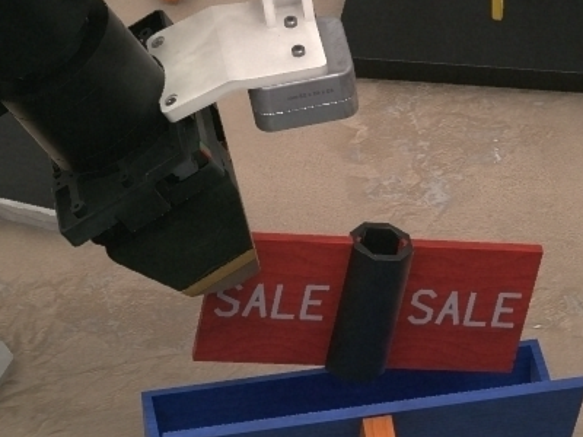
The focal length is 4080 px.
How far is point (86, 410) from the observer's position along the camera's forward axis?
1887mm

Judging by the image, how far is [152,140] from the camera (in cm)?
161.6

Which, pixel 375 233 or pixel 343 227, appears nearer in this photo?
pixel 375 233

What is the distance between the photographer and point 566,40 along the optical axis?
2.07 m

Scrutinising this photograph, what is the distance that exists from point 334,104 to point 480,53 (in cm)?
45.9

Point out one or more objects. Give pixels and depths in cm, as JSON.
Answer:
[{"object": "red sale sign", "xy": [423, 312], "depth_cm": 172.3}]

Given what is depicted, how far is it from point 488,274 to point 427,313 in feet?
0.10

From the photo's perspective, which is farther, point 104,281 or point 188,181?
point 104,281

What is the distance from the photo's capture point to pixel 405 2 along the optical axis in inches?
82.67

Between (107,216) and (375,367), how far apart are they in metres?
0.17

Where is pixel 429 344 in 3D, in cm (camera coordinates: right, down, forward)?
(5.9, 5.4, 173.4)

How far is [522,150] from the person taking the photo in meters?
2.02

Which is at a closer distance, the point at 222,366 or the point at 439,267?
the point at 439,267

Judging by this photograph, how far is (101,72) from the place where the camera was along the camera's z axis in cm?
159.5

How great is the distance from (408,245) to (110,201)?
0.16 metres

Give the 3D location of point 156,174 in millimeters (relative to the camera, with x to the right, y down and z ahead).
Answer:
(-53, -17, 1600)

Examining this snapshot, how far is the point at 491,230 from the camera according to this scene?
197.7 cm

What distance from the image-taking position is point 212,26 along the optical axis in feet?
5.35
